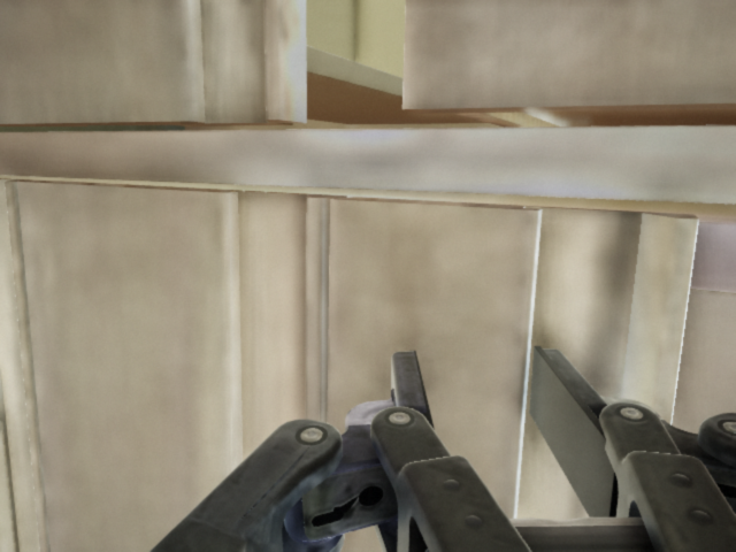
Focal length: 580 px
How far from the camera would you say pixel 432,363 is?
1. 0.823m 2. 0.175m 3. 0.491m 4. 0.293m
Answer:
2
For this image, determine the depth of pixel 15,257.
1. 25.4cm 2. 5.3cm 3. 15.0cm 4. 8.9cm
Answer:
1
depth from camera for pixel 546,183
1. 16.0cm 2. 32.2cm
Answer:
1
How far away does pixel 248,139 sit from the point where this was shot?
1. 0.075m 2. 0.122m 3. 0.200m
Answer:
3
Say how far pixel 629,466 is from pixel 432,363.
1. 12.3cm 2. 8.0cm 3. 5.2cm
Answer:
2
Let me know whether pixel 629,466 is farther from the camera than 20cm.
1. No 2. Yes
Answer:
1
